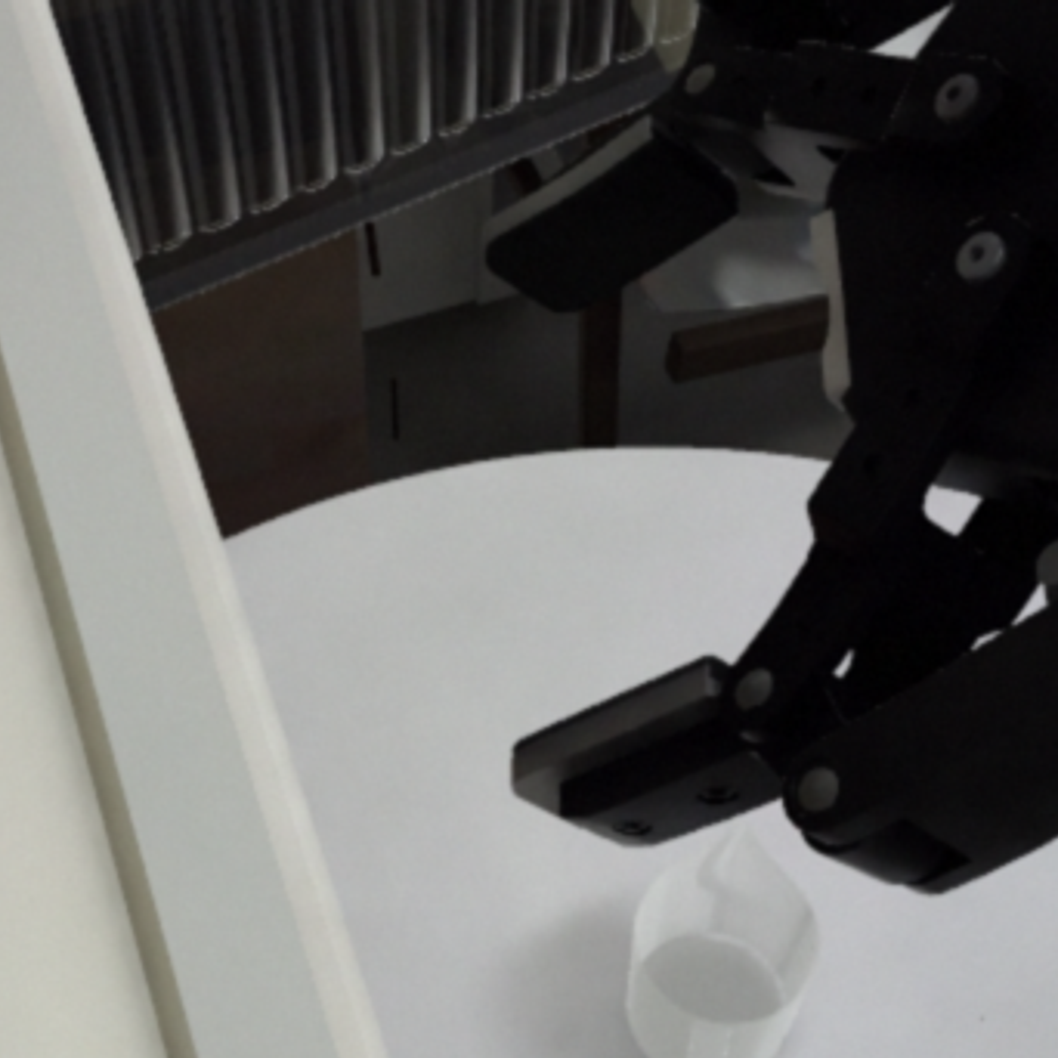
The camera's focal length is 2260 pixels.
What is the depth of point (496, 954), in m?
1.033
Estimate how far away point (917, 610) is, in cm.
28.1
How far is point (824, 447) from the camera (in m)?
2.076
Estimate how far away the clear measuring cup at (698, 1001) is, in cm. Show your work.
Real size ≈ 7.6 cm
Edges: (628, 968), (782, 1042)
Size in pixels = √((782 − 628)² + (1042 − 968)²) = 171 px
Depth = focal length × real size ÷ size in pixels = 2260 × 7.6 ÷ 171 = 100.4 cm
